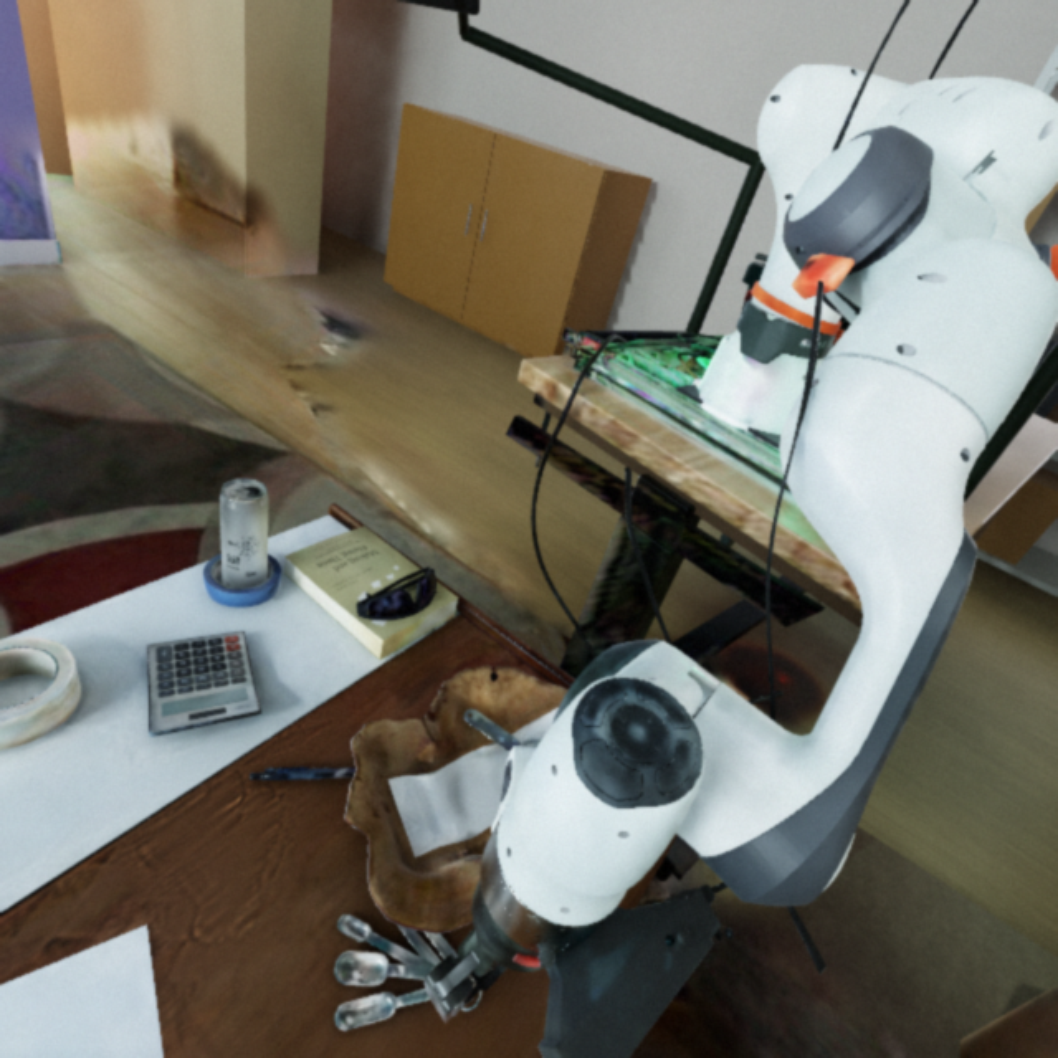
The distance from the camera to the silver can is 0.763 metres.
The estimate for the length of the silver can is 0.146 metres.
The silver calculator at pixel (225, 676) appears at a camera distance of 0.701 metres.
